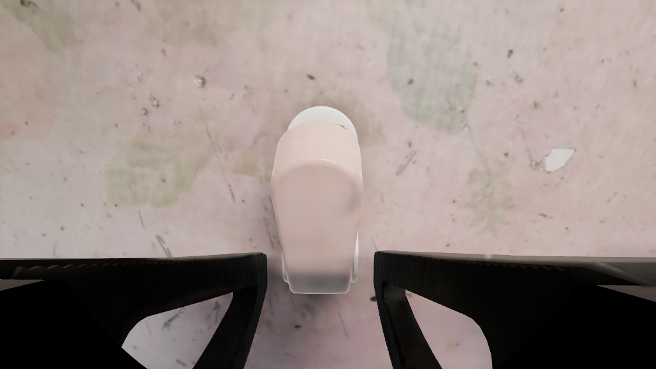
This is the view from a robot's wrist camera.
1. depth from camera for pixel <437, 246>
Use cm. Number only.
11.2
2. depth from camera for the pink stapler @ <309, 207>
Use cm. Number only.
5.4
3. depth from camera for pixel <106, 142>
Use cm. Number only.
9.8
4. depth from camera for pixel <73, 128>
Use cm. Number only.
9.6
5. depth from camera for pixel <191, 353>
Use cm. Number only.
13.0
